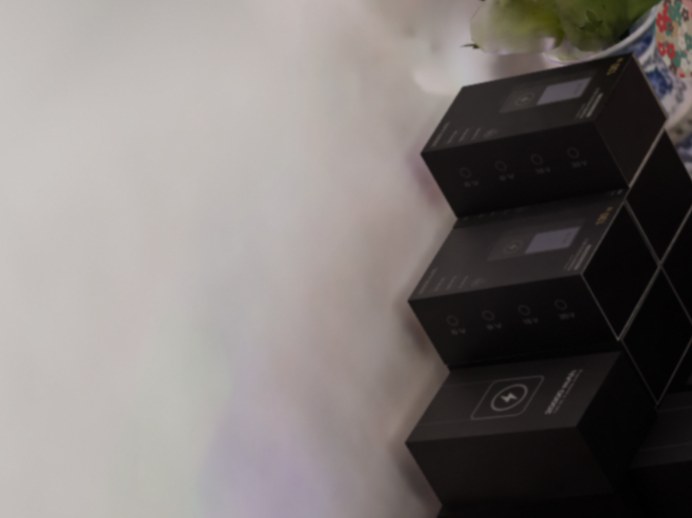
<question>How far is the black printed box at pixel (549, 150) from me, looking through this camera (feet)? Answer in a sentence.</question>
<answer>The distance between the lens and the black printed box at pixel (549, 150) is 11.0 feet.</answer>
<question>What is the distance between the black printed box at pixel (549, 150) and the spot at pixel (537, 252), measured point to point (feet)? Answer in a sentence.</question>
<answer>The black printed box at pixel (549, 150) and the spot at pixel (537, 252) are 0.3 feet apart.</answer>
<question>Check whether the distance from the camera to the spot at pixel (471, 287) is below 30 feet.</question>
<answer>yes</answer>
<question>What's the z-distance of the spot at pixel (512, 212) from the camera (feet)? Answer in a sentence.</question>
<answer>The spot at pixel (512, 212) appears at a camera distance of 11.2 feet.</answer>
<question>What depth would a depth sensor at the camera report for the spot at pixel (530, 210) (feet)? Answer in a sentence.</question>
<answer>The spot at pixel (530, 210) sits 11.1 feet from the camera.</answer>
